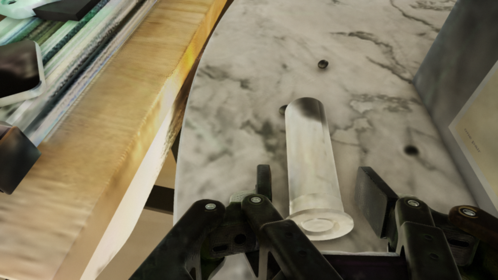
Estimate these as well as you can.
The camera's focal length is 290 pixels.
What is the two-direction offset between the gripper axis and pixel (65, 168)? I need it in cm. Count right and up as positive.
(-17.8, -1.8)

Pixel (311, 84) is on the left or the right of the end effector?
right

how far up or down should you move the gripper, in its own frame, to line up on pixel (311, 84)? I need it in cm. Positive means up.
4.1

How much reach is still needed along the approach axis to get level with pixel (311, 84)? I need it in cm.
8.6

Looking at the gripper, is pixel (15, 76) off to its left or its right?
left

